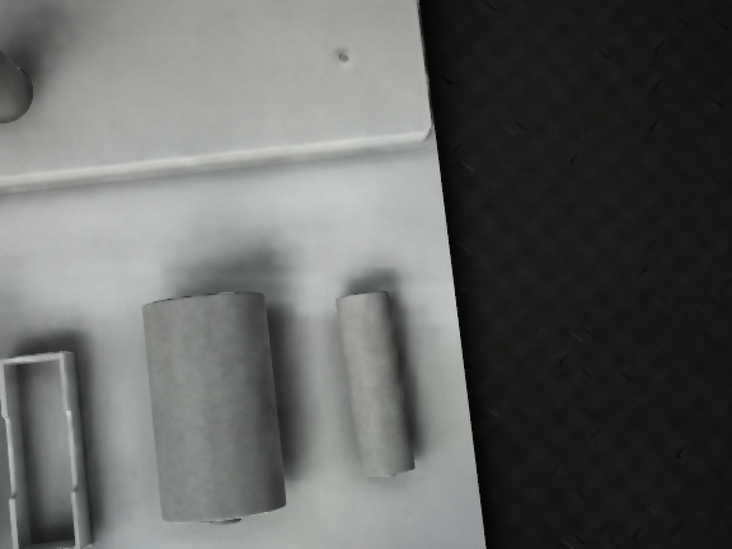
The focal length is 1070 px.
<question>Could you estimate how far the slim grey cylinder at (364, 311) is from the camera? (Unit: m) Roughly is fine.</question>
<answer>I'd estimate 0.29 m.</answer>
<question>Which is closer: the spot at (611, 292), the thick grey cylinder at (228, 347)?</question>
<answer>Should be the thick grey cylinder at (228, 347).</answer>
<question>Let me know the depth of the spot at (71, 252). (Unit: m) Roughly is fine.</question>
<answer>0.31 m from the camera.</answer>
<question>How much distance lies between the spot at (73, 106) and the thick grey cylinder at (228, 347), point to point? (Unit: m) Roughly is fine.</question>
<answer>It's about 0.08 m.</answer>
<question>What distance is there between the spot at (611, 292) and the slim grey cylinder at (364, 311)? (Unit: m) Roughly is fine.</question>
<answer>~0.08 m</answer>
